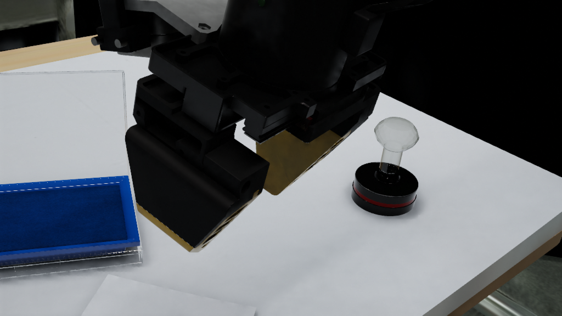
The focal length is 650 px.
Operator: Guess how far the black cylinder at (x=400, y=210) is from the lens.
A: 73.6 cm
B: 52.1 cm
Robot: B
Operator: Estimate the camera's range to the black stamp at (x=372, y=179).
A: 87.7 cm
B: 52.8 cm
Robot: B
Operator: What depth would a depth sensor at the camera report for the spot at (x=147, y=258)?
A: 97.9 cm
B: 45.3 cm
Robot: B
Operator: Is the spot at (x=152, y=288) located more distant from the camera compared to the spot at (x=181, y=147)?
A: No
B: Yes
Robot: B
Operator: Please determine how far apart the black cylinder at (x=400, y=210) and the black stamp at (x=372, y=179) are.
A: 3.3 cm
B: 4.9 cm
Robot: A
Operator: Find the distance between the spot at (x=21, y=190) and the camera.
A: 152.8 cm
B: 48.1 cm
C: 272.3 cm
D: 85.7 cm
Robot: B
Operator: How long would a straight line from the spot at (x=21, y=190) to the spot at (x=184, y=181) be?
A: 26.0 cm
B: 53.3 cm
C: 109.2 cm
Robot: A
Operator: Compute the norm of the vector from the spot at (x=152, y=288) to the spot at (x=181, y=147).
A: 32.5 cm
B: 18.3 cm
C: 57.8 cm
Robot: B
